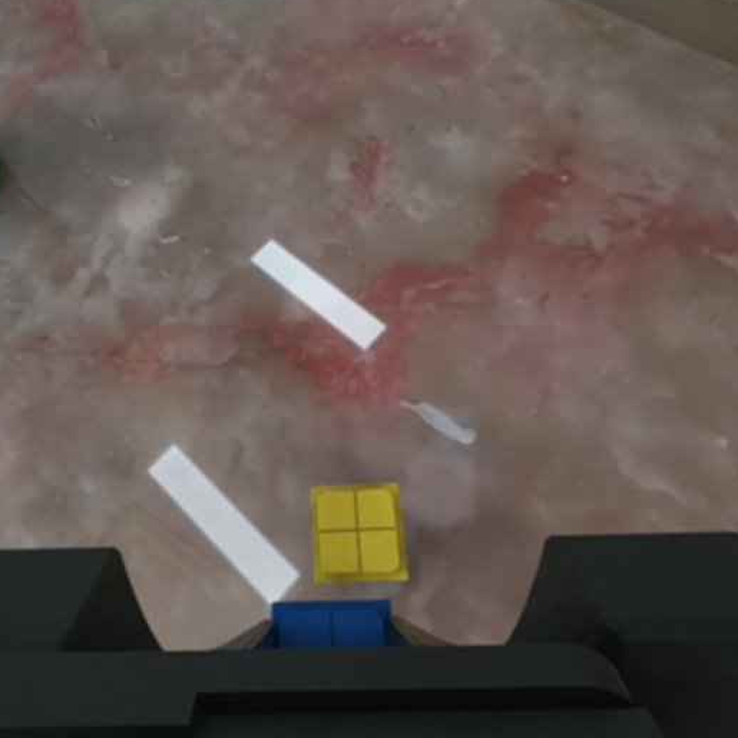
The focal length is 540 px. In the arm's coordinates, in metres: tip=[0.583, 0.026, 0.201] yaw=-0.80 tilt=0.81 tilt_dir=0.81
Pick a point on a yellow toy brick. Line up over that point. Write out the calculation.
Yellow toy brick: pixel (351, 539)
Going straight down, the gripper lands at: (340, 610)
Offset right in the picture ≈ 0.009 m
Offset up in the picture ≈ 0.025 m
Picture right, in the arm's axes = (cos(yaw), sin(yaw)) = (cos(-0.80), sin(-0.80)) = (0.697, -0.717)
Picture up, in the arm's axes = (-sin(yaw), cos(yaw)) = (0.717, 0.697)
Move = offset right × picture right + offset up × picture up = 0.009 × (0.697, -0.717) + 0.025 × (0.717, 0.697) = (0.024, 0.011) m
New position = tip + move = (0.583, 0.026) + (0.024, 0.011) = (0.607, 0.037) m
Length of the move = √(0.024² + 0.011²) = 0.026 m
Lined up before moving (within 0.02 m)? 0.026 ≥ 0.02, so no
